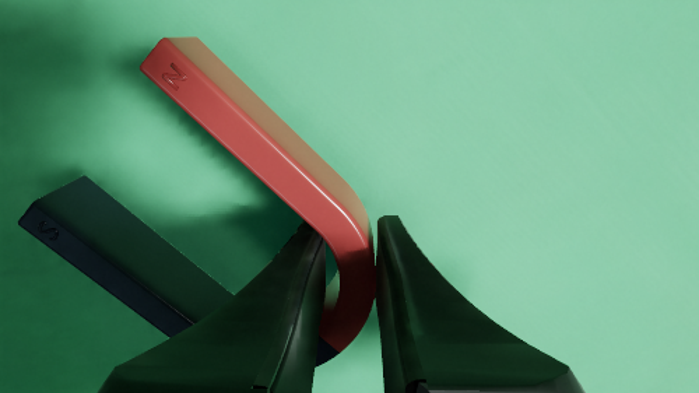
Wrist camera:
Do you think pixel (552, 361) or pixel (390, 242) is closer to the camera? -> I'd say pixel (552, 361).
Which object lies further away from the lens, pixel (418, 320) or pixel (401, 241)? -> I think pixel (401, 241).
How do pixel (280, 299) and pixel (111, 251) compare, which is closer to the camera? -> Should be pixel (280, 299).
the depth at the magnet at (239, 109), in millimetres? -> 92 millimetres from the camera.
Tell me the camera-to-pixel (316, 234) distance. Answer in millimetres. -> 104 millimetres.
